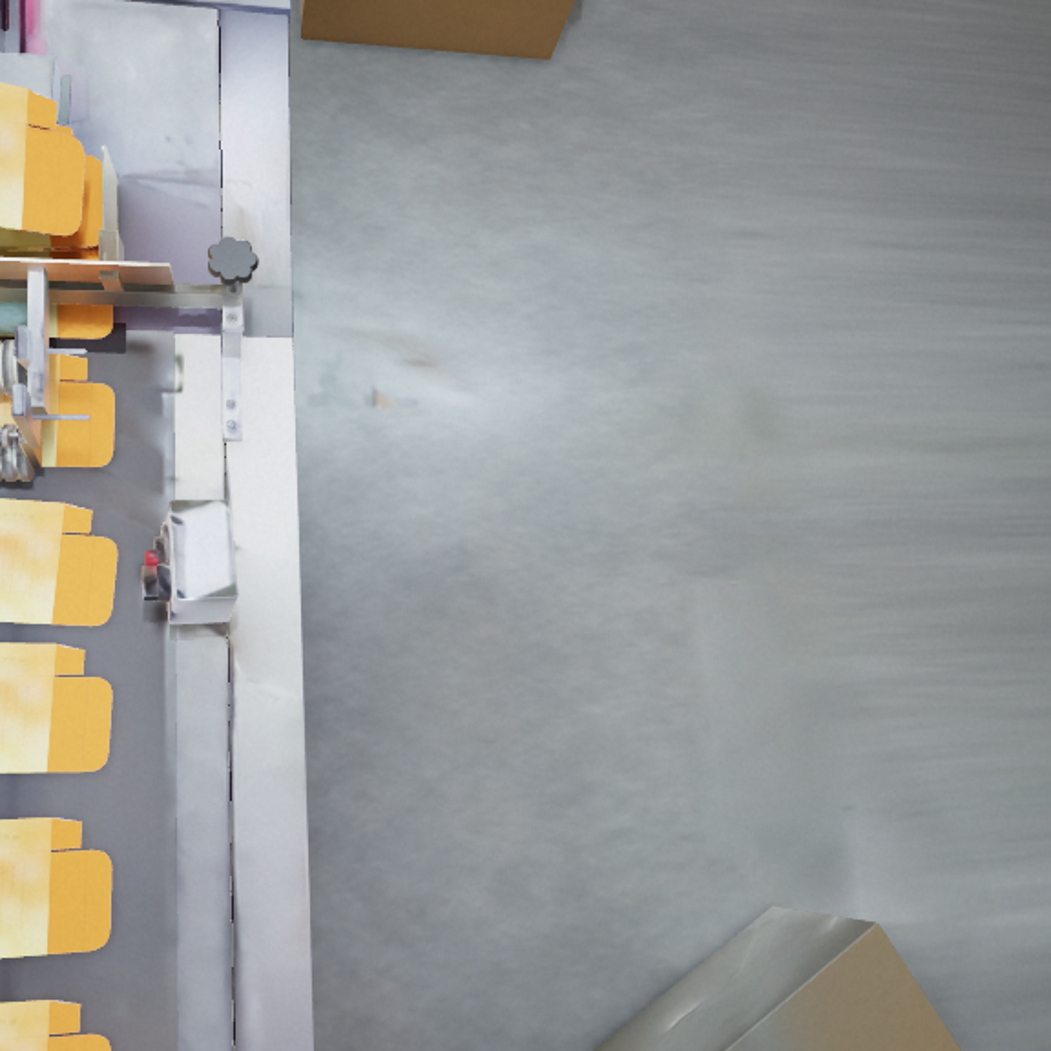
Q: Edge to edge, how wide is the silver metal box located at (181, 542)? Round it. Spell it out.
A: three inches
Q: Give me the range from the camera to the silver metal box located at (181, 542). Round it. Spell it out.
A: forty-two inches
